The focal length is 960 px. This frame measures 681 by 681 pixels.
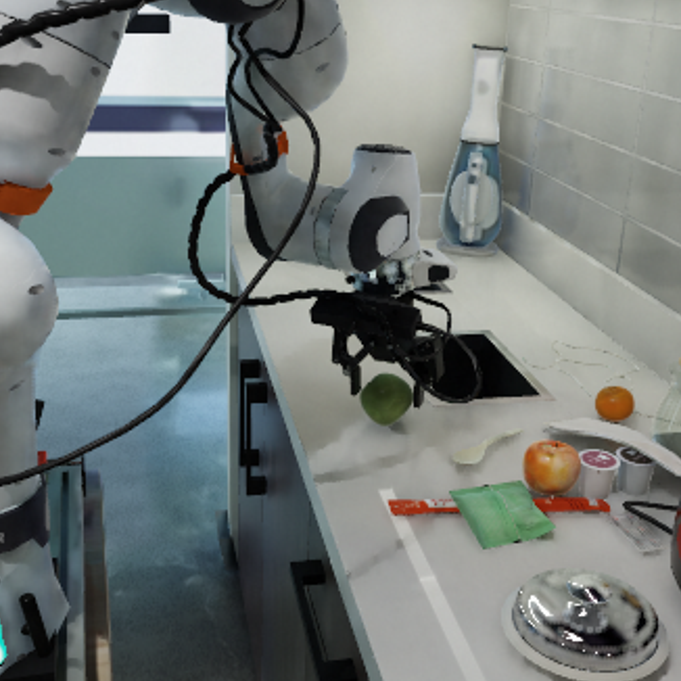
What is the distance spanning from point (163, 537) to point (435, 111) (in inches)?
51.69

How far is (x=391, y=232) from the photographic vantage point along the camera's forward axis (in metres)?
1.085

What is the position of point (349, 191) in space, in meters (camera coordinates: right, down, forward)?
(0.011, -0.168, 1.078)

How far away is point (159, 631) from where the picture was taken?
2208mm

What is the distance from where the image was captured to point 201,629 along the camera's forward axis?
7.280 ft

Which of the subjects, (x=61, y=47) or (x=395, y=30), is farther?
(x=395, y=30)

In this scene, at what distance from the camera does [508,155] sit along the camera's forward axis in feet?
6.860

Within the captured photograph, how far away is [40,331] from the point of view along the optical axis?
691 mm

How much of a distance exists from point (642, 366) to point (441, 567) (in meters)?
0.675

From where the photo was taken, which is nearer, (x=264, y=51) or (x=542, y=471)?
(x=264, y=51)

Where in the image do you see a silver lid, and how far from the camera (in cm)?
[573, 598], 88.9 cm

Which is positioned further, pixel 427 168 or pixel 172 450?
pixel 172 450

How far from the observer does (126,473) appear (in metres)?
2.874

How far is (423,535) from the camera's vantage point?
105.0 cm

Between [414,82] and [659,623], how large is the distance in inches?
56.86

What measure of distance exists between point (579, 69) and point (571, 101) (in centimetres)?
6.2

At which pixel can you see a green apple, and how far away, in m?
(381, 402), 1.264 m

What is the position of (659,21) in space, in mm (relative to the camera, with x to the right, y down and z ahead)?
(494, -494, 1467)

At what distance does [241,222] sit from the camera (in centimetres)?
208.8
